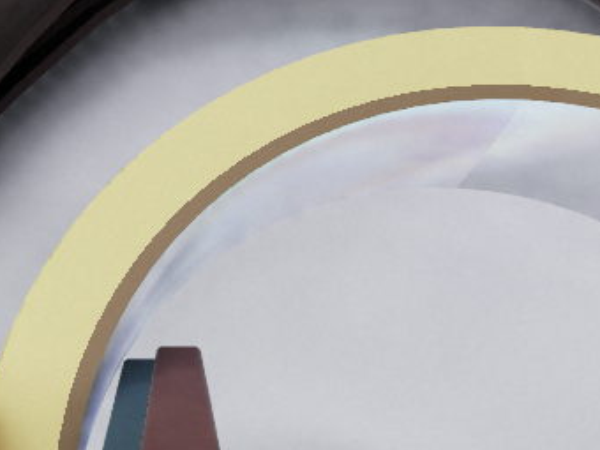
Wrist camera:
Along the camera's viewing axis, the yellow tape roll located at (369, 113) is 11.4cm out.
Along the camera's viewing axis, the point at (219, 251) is 13.0cm out.
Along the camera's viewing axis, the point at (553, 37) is 11.8cm out.
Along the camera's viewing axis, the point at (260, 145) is 11.2cm out.
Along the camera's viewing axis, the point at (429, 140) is 12.3cm out.
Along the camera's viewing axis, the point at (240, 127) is 11.2cm out.
